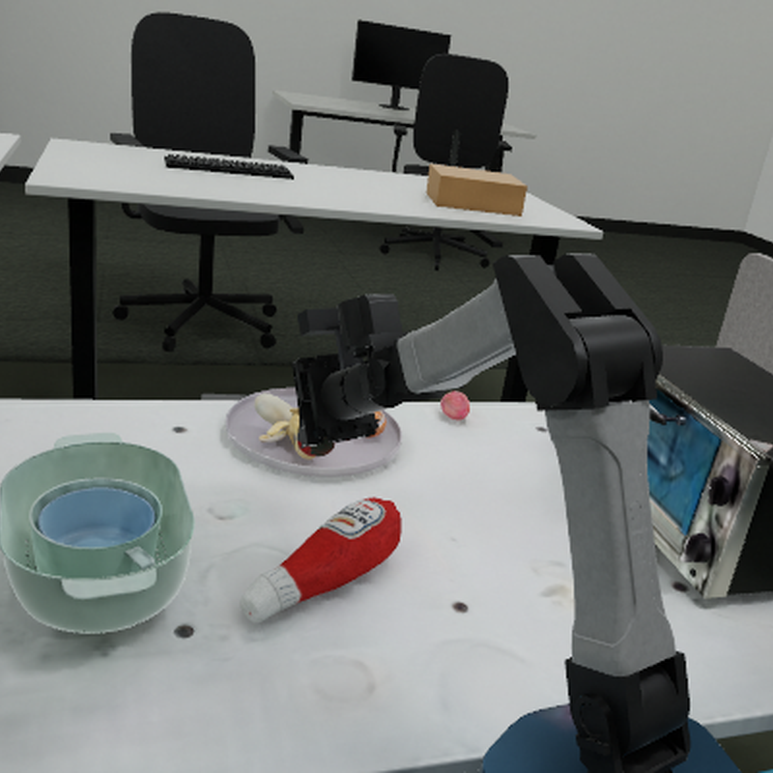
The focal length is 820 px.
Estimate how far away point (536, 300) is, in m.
0.600
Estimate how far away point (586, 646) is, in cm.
61.3
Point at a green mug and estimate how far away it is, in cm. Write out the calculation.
Pixel: (114, 559)
Edges: (31, 527), (159, 527)
Span in the image = 159 - 31 = 128 px
True span ≈ 13.1 cm
Distance from the camera = focal length · true span / span in the image = 820 · 13.1 / 128 = 83.9 cm
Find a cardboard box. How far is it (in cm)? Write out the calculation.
Pixel: (445, 194)
Edges: (427, 184), (525, 197)
Span in the image = √((525 - 427)² + (197 - 184)²) = 99 px
True span ≈ 29.9 cm
Distance from the camera = focal length · true span / span in the image = 820 · 29.9 / 99 = 247.7 cm
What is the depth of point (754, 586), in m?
1.027
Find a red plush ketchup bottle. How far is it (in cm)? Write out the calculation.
Pixel: (352, 549)
Edges: (306, 539), (338, 587)
Span in the image = √((338 - 306)² + (587 - 539)²) = 58 px
True span ≈ 6.4 cm
Distance from the camera = focal length · true span / span in the image = 820 · 6.4 / 58 = 90.5 cm
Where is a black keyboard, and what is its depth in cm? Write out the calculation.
Pixel: (257, 167)
Edges: (164, 160), (291, 172)
Span in the image = √((291 - 164)² + (172 - 160)²) = 128 px
True span ≈ 35.5 cm
Distance from the camera = focal length · true span / span in the image = 820 · 35.5 / 128 = 227.4 cm
